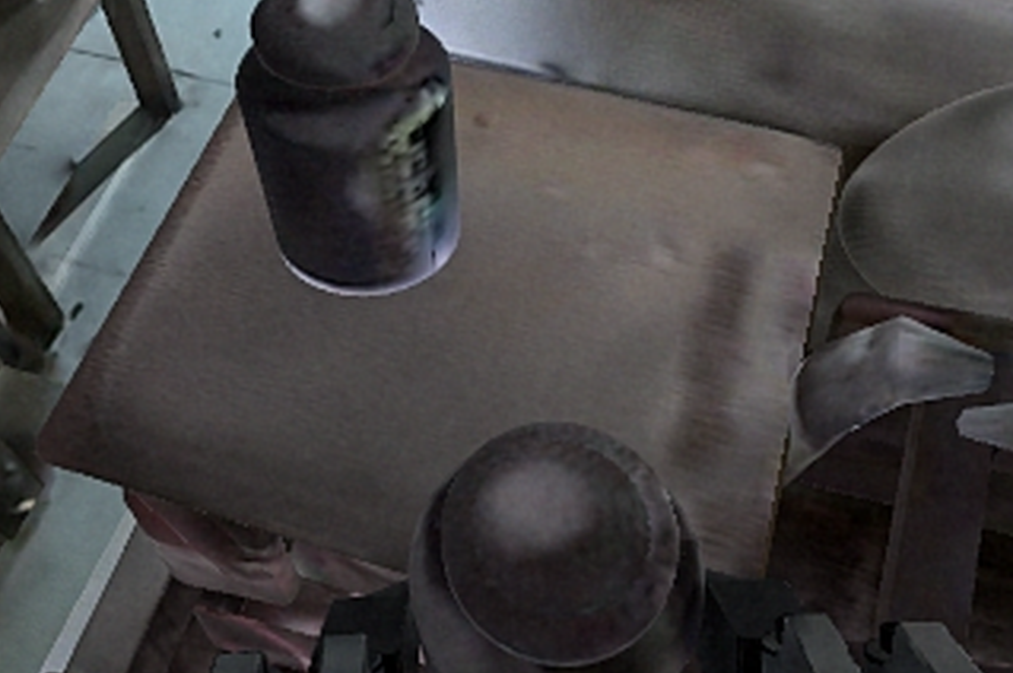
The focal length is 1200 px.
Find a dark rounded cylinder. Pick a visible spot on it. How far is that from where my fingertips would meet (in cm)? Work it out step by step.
Where the fingertips would meet: at (547, 578), depth: about 22.8 cm
Dark rounded cylinder: at (592, 553), depth: about 17.7 cm
Forward = object depth - fingertip depth = 17.7 - 22.8 = -5.1 cm
Right of the fingertips: about 0.4 cm
Down from the fingertips: about -1.6 cm
Distance = sqrt(forward^2 + right^2 + down^2) = sqrt((-5.1)^2 + 0.4^2 + (-1.6)^2) = 5.4 cm
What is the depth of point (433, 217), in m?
0.315
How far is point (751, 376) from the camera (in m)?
0.317
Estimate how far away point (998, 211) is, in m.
0.451
